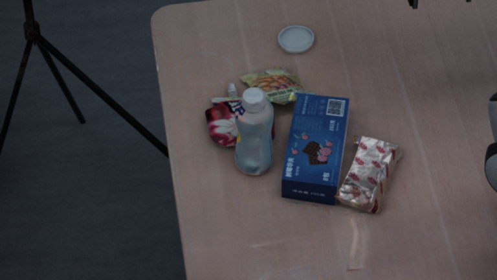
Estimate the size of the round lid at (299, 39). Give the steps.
Real size ~ 7.0 cm
Endpoints: (277, 39), (313, 39)
Size in pixels = 313 - 277 = 36 px
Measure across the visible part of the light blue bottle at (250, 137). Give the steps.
Real size ~ 6.1 cm
Endpoints: (237, 137), (271, 137)
Size in pixels = 271 - 237 = 34 px
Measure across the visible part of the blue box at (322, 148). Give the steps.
Real size ~ 10.1 cm
Endpoints: (287, 143), (343, 152)
Size in pixels = sqrt((343 - 287)**2 + (152 - 143)**2) = 57 px
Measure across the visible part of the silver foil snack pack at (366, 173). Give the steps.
Real size ~ 7.6 cm
Endpoints: (350, 167), (389, 181)
Size in pixels = sqrt((389 - 350)**2 + (181 - 167)**2) = 41 px
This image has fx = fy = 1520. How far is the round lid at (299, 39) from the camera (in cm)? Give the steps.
Depth = focal length * real size / size in pixels = 1520 * 7.0 / 36 = 295.6 cm
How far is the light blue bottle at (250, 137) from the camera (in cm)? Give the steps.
Depth = focal length * real size / size in pixels = 1520 * 6.1 / 34 = 272.7 cm
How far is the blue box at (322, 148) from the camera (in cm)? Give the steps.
Depth = focal length * real size / size in pixels = 1520 * 10.1 / 57 = 269.3 cm
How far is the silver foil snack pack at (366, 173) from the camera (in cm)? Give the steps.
Depth = focal length * real size / size in pixels = 1520 * 7.6 / 41 = 281.8 cm
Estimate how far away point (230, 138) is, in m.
2.724
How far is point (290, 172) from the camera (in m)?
2.639
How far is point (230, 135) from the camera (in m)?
2.722
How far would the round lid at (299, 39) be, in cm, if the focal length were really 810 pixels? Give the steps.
Depth = focal length * real size / size in pixels = 810 * 7.0 / 36 = 157.5 cm
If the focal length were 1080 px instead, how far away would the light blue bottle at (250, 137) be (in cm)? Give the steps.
Depth = focal length * real size / size in pixels = 1080 * 6.1 / 34 = 193.8 cm
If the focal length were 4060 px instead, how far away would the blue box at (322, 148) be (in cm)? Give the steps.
Depth = focal length * real size / size in pixels = 4060 * 10.1 / 57 = 719.4 cm
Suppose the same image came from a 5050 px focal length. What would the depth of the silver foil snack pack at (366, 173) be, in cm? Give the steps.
Depth = focal length * real size / size in pixels = 5050 * 7.6 / 41 = 936.1 cm
